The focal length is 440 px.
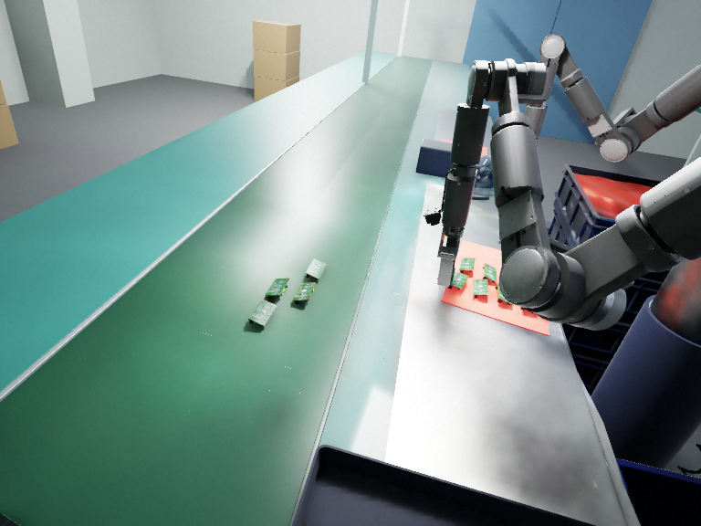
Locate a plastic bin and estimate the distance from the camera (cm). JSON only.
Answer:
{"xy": [570, 193], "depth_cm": 130.1}

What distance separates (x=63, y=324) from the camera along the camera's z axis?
0.66m

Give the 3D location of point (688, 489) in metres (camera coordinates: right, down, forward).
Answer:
(0.473, 0.317, 0.610)

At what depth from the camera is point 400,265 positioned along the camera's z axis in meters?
0.92

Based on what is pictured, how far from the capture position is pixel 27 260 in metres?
0.79

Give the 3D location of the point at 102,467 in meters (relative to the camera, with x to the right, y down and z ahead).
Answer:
(-0.274, 0.226, 0.483)

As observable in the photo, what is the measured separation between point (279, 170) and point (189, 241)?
0.50 m

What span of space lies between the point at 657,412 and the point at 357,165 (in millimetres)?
1040

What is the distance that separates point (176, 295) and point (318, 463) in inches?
16.16

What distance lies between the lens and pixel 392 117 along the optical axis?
214.5 centimetres

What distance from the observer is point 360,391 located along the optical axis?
612 millimetres

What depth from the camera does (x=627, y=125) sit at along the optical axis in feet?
3.84

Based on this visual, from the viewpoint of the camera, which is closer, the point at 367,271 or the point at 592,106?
the point at 367,271

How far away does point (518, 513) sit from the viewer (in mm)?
465

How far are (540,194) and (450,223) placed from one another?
19.9 centimetres

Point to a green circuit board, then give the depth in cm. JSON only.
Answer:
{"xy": [260, 314], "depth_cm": 71.5}

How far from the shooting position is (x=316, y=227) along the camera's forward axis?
1036mm

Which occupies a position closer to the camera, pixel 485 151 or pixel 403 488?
pixel 403 488

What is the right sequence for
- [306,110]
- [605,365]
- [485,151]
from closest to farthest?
[605,365], [485,151], [306,110]
